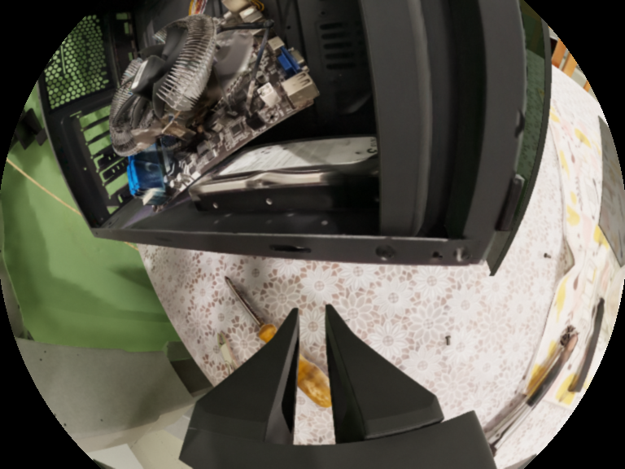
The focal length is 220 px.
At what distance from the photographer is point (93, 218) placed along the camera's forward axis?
18.2 cm

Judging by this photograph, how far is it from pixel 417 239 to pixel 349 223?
0.039 metres

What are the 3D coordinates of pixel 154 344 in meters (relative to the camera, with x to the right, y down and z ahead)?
(-0.698, 0.482, 0.694)

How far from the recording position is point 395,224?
3.49 inches

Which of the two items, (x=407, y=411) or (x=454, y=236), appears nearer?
(x=407, y=411)

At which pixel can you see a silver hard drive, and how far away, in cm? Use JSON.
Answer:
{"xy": [295, 176], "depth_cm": 11.6}

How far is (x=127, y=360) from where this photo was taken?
0.294 meters

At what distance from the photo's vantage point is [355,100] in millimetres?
201

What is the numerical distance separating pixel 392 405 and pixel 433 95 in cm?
9.8

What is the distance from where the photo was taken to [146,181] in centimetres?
14.0

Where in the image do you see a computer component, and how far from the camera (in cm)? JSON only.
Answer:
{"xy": [212, 89], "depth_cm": 14.1}

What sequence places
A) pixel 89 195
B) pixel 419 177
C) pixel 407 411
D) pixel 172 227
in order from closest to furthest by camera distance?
1. pixel 407 411
2. pixel 419 177
3. pixel 172 227
4. pixel 89 195

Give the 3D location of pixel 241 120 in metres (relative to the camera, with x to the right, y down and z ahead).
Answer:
(-0.054, -0.086, 0.144)

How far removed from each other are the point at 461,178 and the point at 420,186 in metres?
0.018

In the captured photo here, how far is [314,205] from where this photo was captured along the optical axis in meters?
0.123

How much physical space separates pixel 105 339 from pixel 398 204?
954mm

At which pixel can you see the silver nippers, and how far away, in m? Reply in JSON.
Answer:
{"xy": [226, 347], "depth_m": 0.193}

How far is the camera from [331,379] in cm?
8.1

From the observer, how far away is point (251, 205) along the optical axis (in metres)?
0.134

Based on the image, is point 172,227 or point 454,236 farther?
point 172,227
